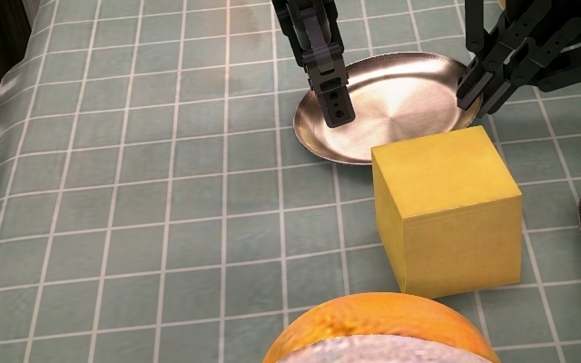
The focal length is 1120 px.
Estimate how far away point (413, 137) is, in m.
0.785
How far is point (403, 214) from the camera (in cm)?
62.8
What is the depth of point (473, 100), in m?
0.778
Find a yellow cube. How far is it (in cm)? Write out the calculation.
Pixel: (439, 185)
Opposite edges: (434, 134), (464, 292)
Size in pixels = sqrt((464 - 434)^2 + (292 - 134)^2) = 161 px
Real size ≈ 9.6 cm
Distance = focal length * real size / size in pixels = 1120 * 9.6 / 161 = 66.8 cm
